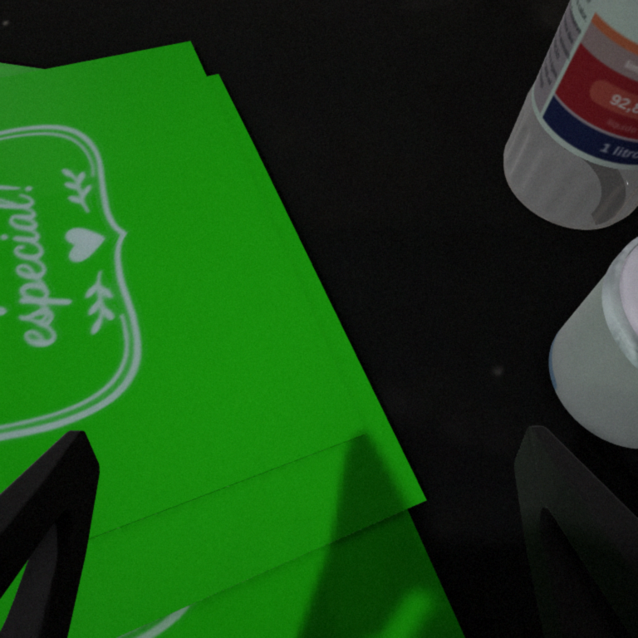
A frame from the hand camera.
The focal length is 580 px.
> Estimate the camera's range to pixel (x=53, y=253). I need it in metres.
0.300 m
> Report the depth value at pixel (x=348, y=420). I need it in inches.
10.6 in
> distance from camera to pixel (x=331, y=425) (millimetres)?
267 mm
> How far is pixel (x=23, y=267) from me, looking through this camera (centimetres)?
29.5 cm
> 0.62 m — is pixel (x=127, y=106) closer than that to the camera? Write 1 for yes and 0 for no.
1
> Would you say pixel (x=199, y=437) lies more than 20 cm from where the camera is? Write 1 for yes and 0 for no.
1
